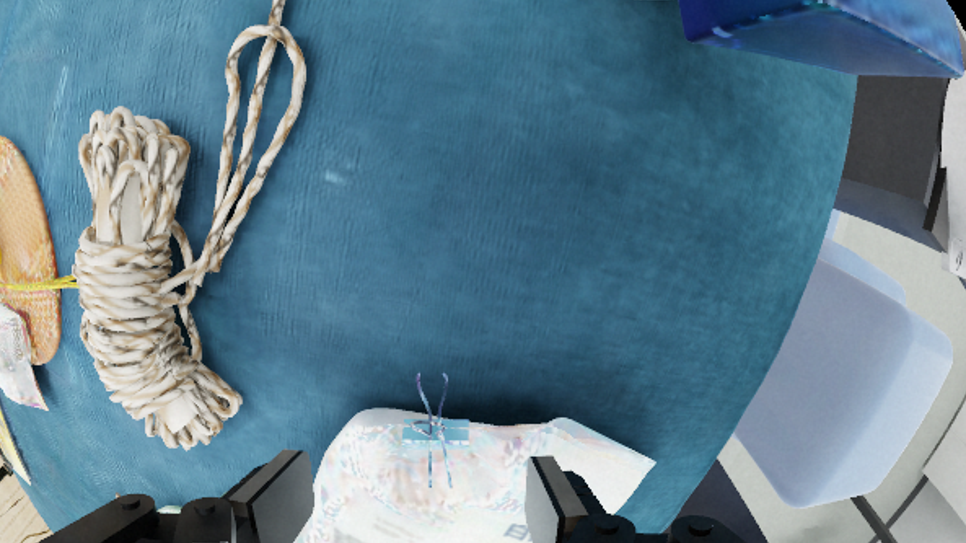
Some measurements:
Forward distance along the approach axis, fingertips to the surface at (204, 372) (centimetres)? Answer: ~5.6 centimetres
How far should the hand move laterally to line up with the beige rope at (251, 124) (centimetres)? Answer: left: 6.2 centimetres
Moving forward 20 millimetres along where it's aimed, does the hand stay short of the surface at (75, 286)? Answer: yep
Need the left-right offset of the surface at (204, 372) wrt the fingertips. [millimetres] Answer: left: 110 millimetres
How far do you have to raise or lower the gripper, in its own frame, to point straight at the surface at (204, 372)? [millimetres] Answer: up: 20 millimetres
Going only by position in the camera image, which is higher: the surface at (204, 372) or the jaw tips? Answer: the surface at (204, 372)
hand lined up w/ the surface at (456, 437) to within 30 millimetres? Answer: yep
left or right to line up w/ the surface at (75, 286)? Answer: left
